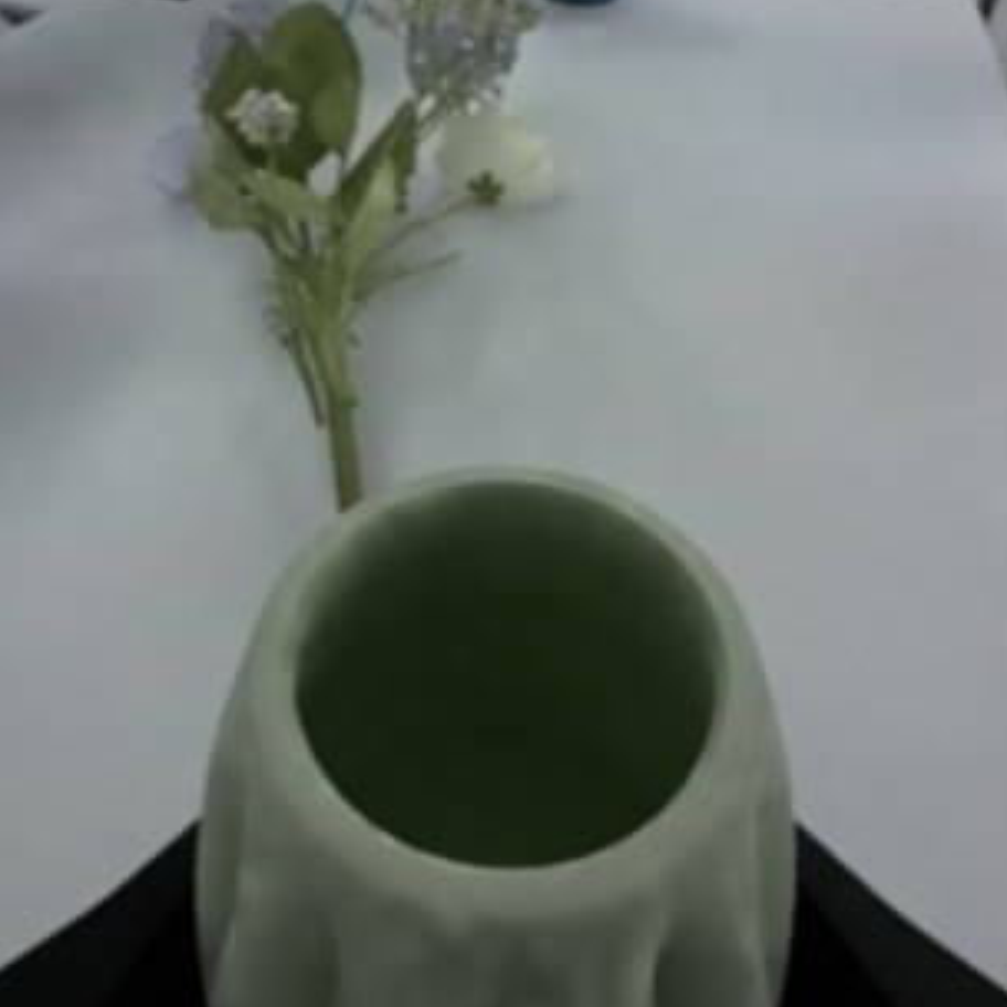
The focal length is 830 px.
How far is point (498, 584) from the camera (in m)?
0.08
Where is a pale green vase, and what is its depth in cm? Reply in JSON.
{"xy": [419, 958], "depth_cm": 4.2}
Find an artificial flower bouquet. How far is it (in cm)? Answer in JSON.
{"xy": [269, 64], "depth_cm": 29.4}
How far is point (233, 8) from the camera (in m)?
0.32
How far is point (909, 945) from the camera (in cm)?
6.6
